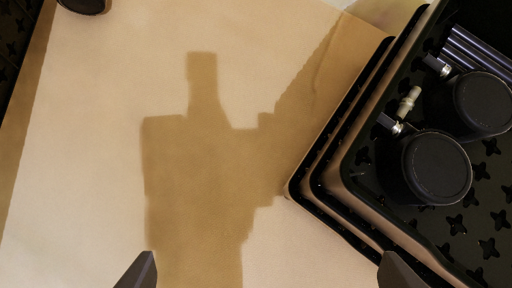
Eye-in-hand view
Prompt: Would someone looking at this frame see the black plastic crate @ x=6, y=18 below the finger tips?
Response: No.

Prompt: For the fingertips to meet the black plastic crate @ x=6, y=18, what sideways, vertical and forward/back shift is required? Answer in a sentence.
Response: The black plastic crate @ x=6, y=18 is 208 mm to the left, 18 mm up and 207 mm forward.

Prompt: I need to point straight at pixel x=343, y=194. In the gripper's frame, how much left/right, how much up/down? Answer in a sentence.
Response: It's 50 mm to the right and 47 mm down in the gripper's frame.

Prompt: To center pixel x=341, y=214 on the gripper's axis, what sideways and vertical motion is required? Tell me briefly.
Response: Move 54 mm to the right and 74 mm down.

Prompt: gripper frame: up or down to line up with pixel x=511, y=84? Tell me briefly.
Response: The gripper should go down.

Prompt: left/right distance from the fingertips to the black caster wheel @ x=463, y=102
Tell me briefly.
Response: That's 131 mm to the right.

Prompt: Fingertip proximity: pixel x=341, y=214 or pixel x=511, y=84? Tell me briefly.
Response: My pick is pixel x=341, y=214.

